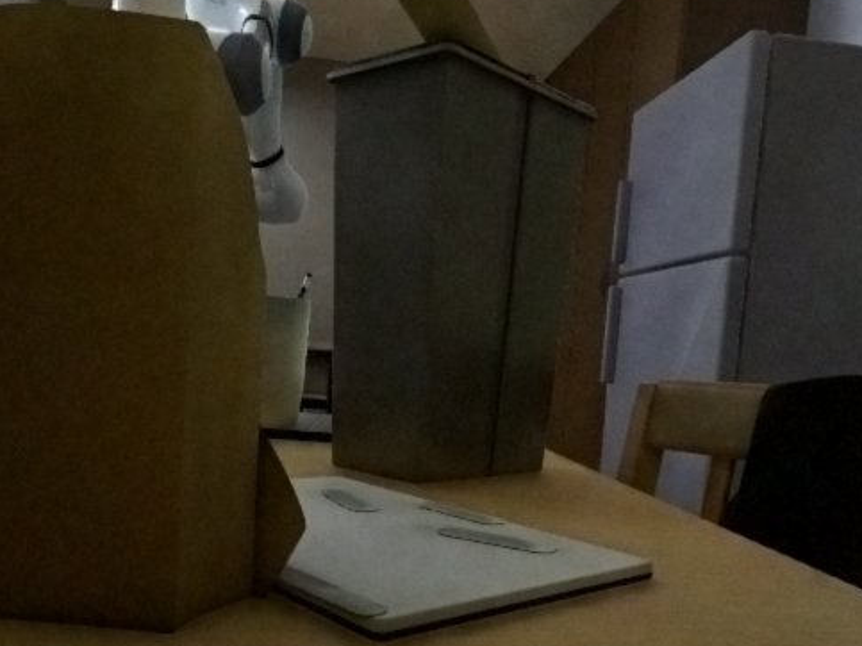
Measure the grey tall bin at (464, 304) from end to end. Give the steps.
Real span ≈ 36.4 cm
Edges: (460, 43), (466, 479)
Apparent span = sqrt((466 - 460)^2 + (479 - 43)^2) = 436 px
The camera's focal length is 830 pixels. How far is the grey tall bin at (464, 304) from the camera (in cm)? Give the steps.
Distance = focal length * real span / apparent span = 830 * 36.4 / 436 = 69.3 cm
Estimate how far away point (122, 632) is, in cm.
31.5
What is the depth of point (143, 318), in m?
0.30
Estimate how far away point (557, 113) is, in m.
0.77
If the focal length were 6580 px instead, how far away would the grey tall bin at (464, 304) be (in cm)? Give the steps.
Distance = focal length * real span / apparent span = 6580 * 36.4 / 436 = 549.3 cm
